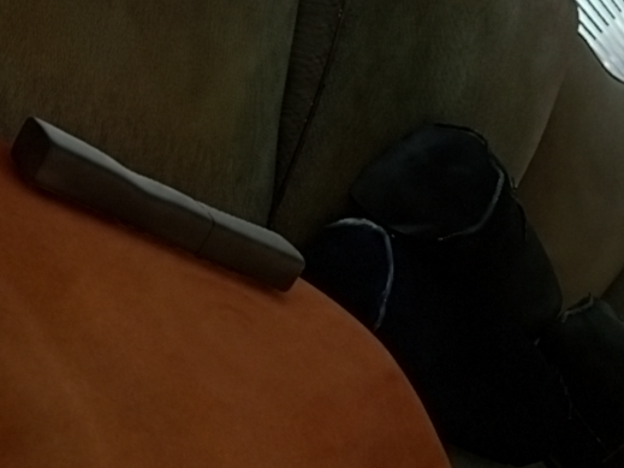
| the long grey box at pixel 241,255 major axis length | 19 cm |
